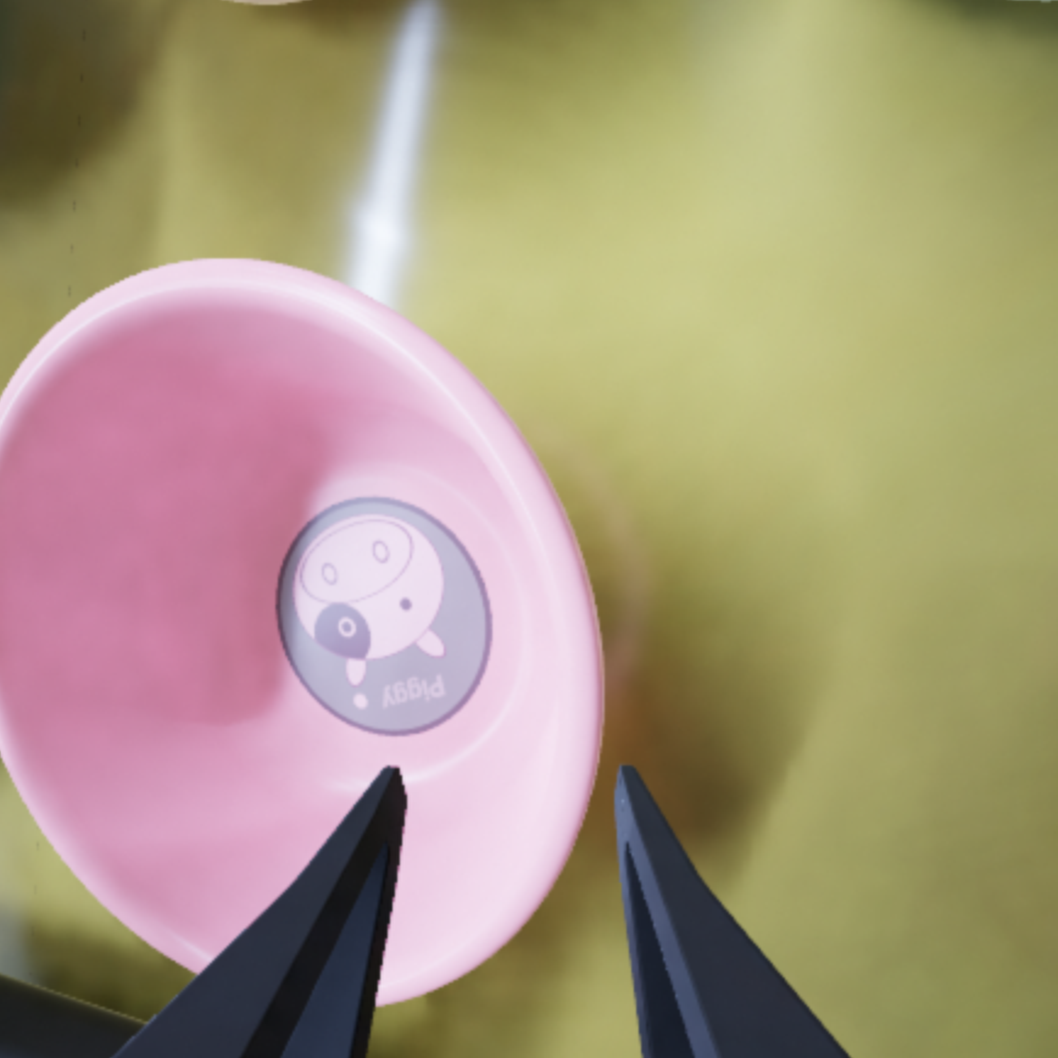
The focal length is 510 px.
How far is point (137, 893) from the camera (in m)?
0.263
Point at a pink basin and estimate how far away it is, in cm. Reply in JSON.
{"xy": [152, 613], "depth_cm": 32.1}
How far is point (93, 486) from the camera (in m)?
0.269
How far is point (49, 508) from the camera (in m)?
0.260
